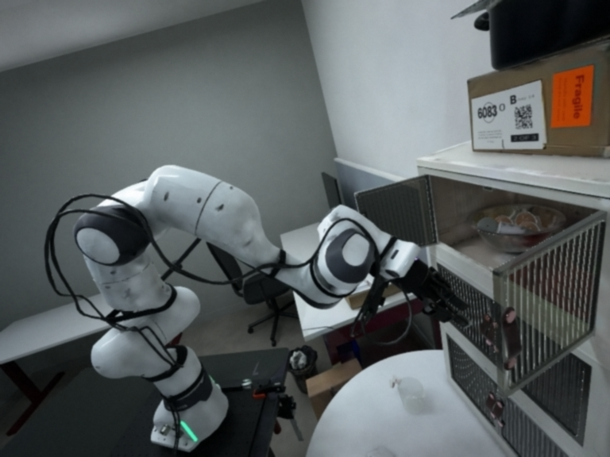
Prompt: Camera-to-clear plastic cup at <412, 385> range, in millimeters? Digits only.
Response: 964

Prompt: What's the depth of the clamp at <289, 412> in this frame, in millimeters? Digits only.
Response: 873

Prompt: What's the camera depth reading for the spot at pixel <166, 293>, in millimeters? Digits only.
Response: 649

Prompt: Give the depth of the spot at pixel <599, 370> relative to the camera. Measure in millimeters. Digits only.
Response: 419

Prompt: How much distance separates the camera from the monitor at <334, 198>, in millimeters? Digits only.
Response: 2387

